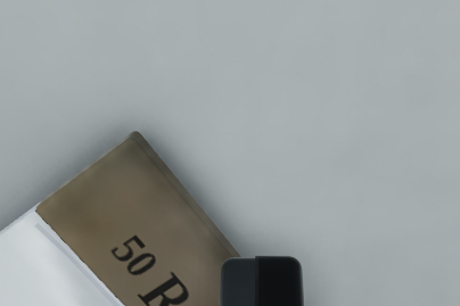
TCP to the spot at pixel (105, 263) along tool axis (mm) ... 14
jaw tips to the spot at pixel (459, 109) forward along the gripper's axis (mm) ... 24
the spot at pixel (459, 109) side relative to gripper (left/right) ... right
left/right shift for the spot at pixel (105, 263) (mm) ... left: 27
